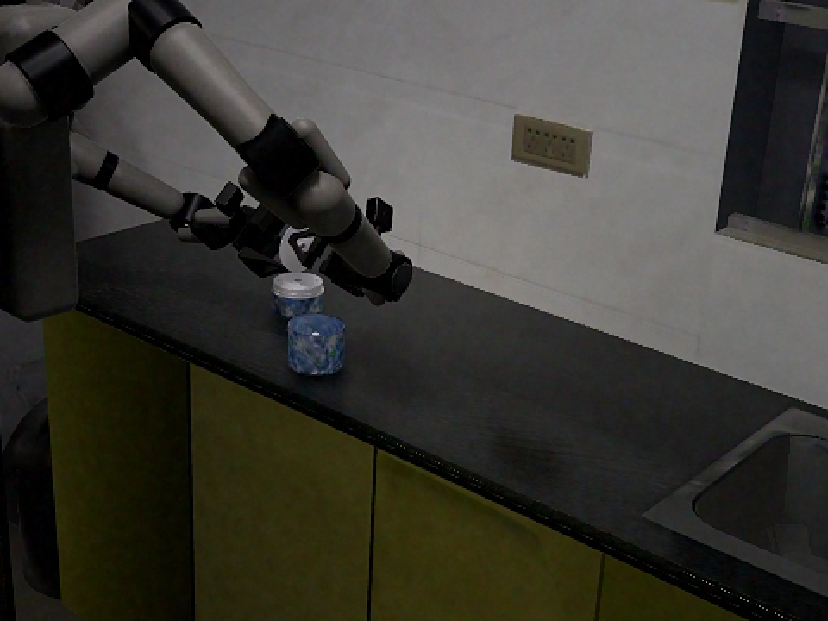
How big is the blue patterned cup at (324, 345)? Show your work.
Actual size: about 8.6 cm
Endpoints: (288, 345), (345, 345)
Apparent size = 345 - 288 = 57 px
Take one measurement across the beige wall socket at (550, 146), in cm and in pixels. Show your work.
Actual size: about 8.2 cm
Endpoints: (545, 168), (556, 122)
Apparent size = sqrt((556 - 545)^2 + (168 - 122)^2) = 47 px
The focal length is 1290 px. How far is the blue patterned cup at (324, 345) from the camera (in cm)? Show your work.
Depth = focal length * actual size / apparent size = 1290 * 8.6 / 57 = 194.6 cm
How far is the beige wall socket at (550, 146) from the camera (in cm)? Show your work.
Depth = focal length * actual size / apparent size = 1290 * 8.2 / 47 = 225.1 cm
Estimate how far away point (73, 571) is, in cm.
254.1
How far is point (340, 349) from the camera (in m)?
1.980
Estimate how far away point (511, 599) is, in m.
1.791
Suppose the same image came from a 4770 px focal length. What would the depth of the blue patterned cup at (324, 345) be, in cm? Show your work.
Depth = focal length * actual size / apparent size = 4770 * 8.6 / 57 = 719.7 cm
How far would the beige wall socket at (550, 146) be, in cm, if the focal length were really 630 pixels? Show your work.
Depth = focal length * actual size / apparent size = 630 * 8.2 / 47 = 109.9 cm
